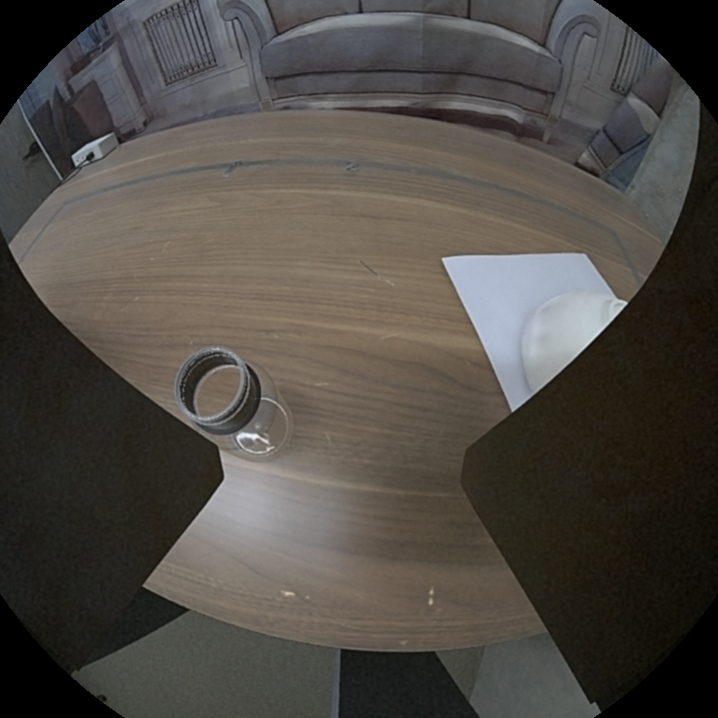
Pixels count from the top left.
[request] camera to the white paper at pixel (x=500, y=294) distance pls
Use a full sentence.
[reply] The depth of the white paper at pixel (x=500, y=294) is 232 mm.
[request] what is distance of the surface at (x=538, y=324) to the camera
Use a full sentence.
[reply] The z-distance from the camera to the surface at (x=538, y=324) is 196 mm.
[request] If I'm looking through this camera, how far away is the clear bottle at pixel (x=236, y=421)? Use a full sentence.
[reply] Seen from the camera, the clear bottle at pixel (x=236, y=421) lies at a depth of 115 mm.
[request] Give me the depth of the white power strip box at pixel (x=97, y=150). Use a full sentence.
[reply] The white power strip box at pixel (x=97, y=150) appears at a camera distance of 398 mm.
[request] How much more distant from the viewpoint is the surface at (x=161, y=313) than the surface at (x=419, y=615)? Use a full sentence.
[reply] In this image, the surface at (x=161, y=313) is behind the surface at (x=419, y=615) by roughly 86 mm.
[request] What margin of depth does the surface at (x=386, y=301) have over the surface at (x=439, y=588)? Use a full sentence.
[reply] The distance from the camera to the surface at (x=386, y=301) exceeds that to the surface at (x=439, y=588) by 89 mm.
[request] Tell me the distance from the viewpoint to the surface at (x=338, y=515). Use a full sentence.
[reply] The surface at (x=338, y=515) has a depth from the camera of 156 mm.
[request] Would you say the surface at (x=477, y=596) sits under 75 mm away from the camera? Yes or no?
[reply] no
